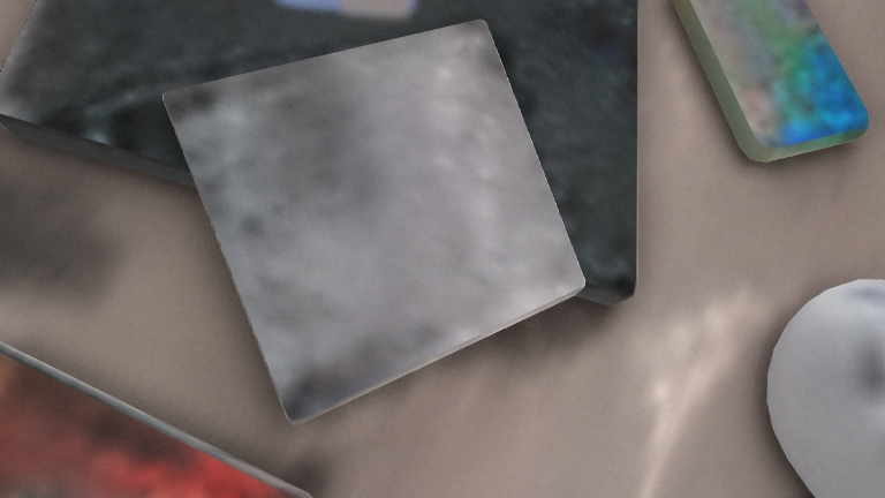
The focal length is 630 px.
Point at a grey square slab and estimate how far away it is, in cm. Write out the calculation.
Pixel: (377, 231)
Edge pixels: (225, 260), (532, 141)
Size in pixels = √((532 − 225)² + (260 − 141)²) = 329 px
Real size ≈ 8.9 cm
Distance = focal length × real size ÷ size in pixels = 630 × 8.9 ÷ 329 = 17.0 cm
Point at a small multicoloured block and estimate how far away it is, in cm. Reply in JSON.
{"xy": [735, 42], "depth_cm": 21.6}
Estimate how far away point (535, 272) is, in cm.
16.6
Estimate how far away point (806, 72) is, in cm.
21.6
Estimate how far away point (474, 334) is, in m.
0.16
